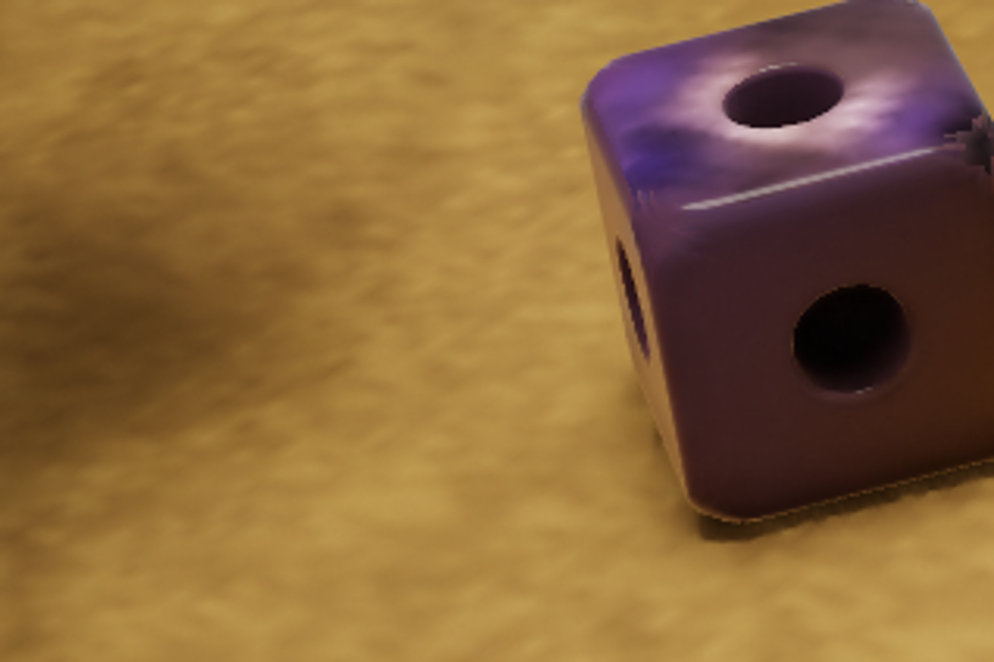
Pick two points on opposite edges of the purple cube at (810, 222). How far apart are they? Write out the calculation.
Physical size: about 4.7 cm
Endpoints: (761, 22), (876, 489)
Apparent size = sqrt((876 - 761)^2 + (489 - 22)^2) = 481 px
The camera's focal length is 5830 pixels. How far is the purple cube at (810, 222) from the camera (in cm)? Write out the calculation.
Depth = focal length * physical size / apparent size = 5830 * 4.7 / 481 = 57.0 cm
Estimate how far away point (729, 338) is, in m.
0.538
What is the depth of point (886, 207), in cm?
53.5
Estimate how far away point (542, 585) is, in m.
0.546
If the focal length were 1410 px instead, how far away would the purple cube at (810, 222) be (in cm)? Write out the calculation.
Depth = focal length * physical size / apparent size = 1410 * 4.7 / 481 = 13.8 cm
